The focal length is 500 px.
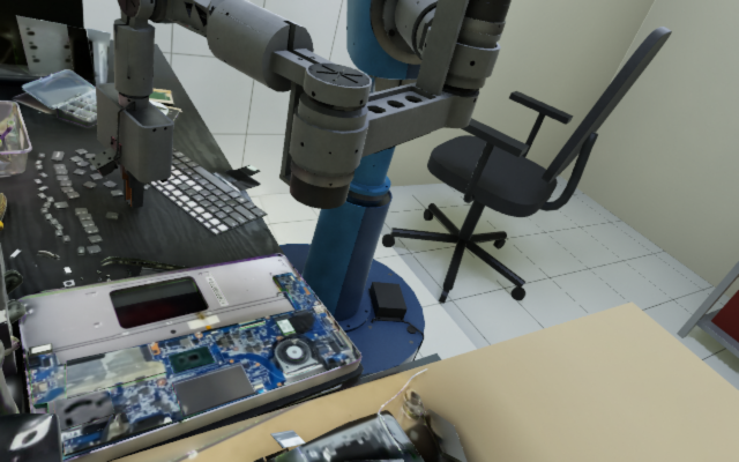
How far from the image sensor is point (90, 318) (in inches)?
22.20

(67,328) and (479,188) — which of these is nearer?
(67,328)

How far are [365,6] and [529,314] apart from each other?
154.5cm

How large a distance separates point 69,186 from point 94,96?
0.322 meters

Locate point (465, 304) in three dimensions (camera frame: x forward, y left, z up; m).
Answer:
(2.010, -0.385, -0.292)

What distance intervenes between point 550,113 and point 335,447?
73.45 inches

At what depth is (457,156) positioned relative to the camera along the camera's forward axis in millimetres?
1962

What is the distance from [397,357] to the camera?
1.321m

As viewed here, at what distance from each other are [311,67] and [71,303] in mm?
382

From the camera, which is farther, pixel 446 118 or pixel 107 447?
pixel 446 118

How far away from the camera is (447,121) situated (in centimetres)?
67.4

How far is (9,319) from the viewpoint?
518 millimetres

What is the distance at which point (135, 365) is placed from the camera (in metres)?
0.518

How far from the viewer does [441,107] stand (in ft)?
2.111

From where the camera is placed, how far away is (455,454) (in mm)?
541

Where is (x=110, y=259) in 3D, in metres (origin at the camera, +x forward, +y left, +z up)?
(0.660, 0.340, -0.037)

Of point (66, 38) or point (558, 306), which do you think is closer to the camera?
point (66, 38)
